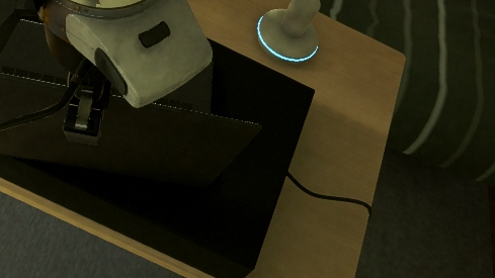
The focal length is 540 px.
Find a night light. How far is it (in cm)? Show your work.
Location: (286, 30)
Edges: (264, 50), (314, 18)
Apparent size = sqrt((314 - 264)^2 + (50 - 18)^2) = 59 px
Real size ≈ 10.9 cm
Depth = focal length * real size / apparent size = 540 * 10.9 / 59 = 99.8 cm
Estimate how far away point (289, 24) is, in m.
1.014
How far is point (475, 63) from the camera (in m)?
2.027
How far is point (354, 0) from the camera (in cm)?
201.5
